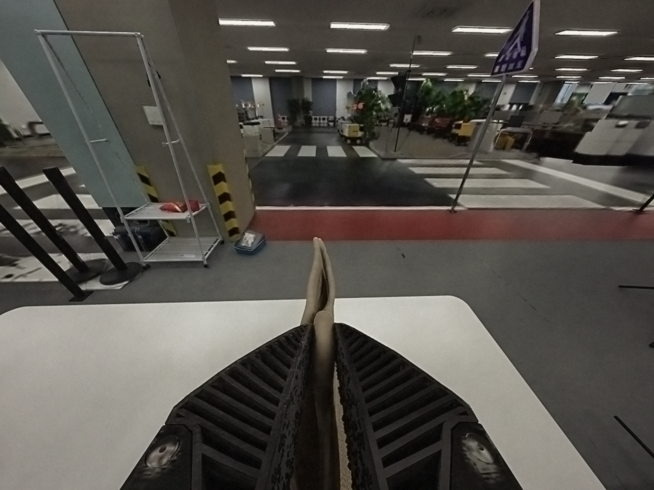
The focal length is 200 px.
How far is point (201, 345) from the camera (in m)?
0.449
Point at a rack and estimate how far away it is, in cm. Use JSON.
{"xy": [199, 245], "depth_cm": 174.8}
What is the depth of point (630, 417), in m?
0.980
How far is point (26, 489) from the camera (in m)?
0.281
